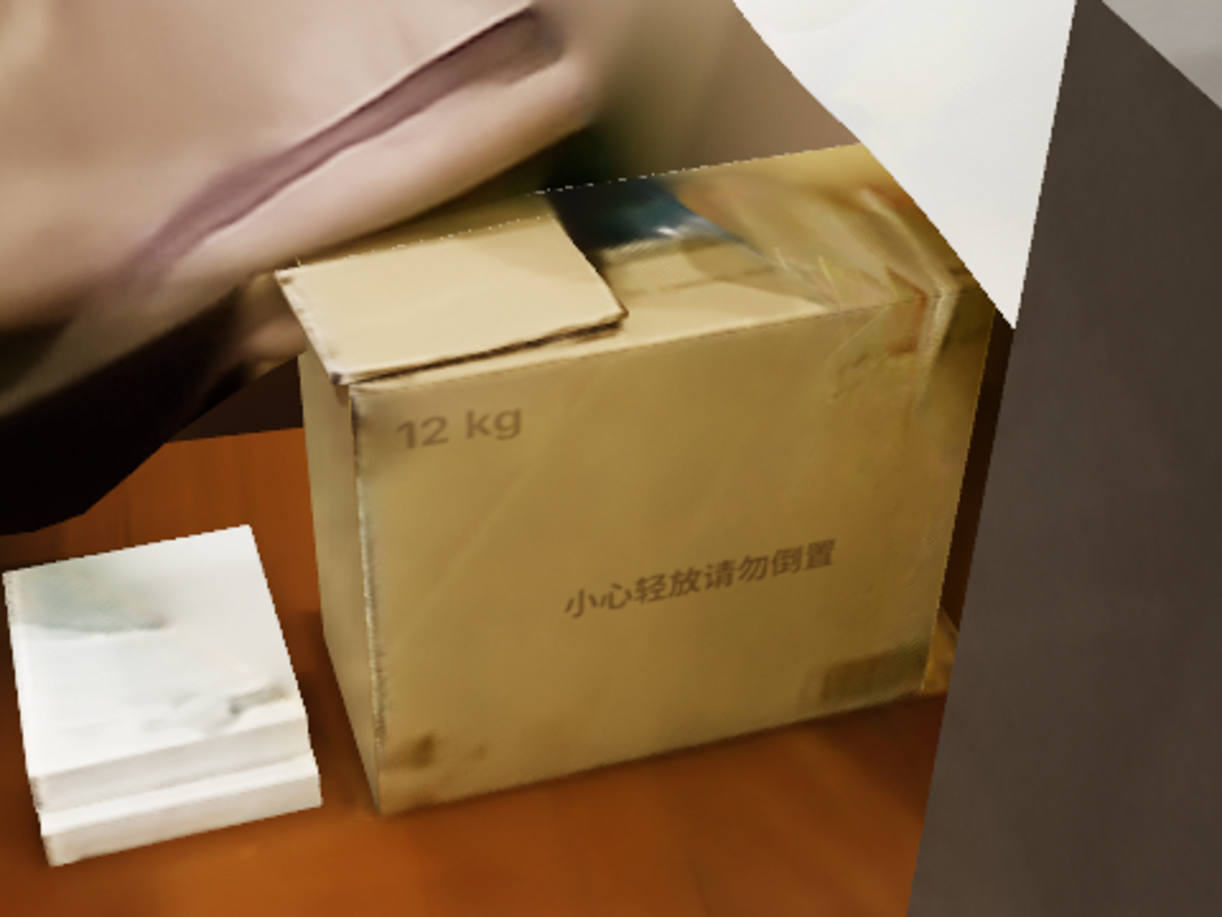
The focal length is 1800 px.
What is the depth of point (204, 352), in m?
0.753
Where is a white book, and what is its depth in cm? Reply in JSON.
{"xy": [194, 650], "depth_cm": 83.8}
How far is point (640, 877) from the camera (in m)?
0.787
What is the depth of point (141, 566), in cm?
88.7
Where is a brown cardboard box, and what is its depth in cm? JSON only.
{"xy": [658, 490], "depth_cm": 74.4}
